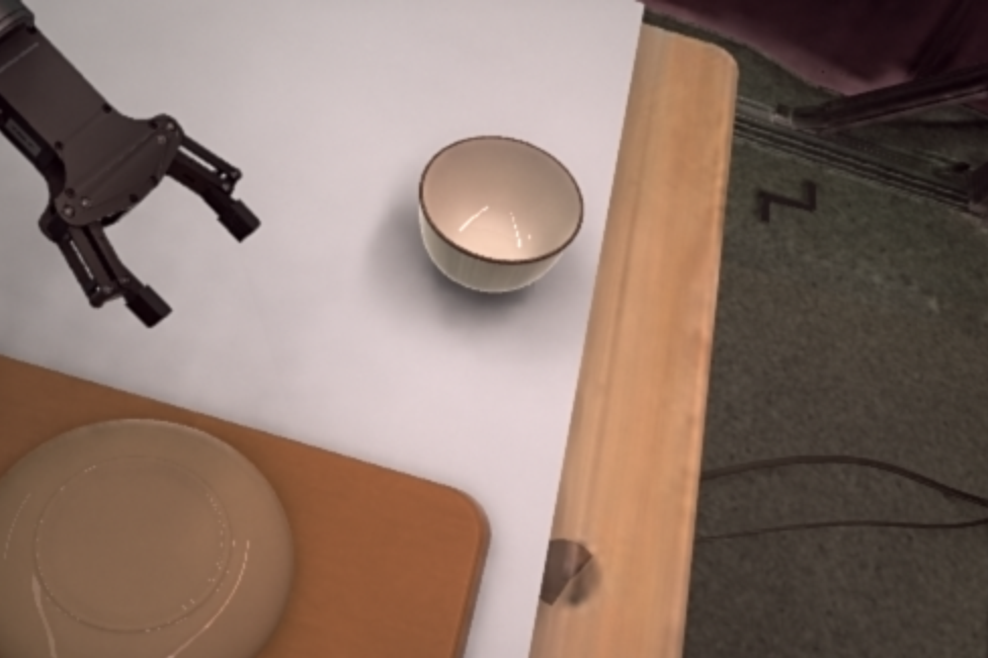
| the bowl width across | 12 cm |
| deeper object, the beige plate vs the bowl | the bowl |
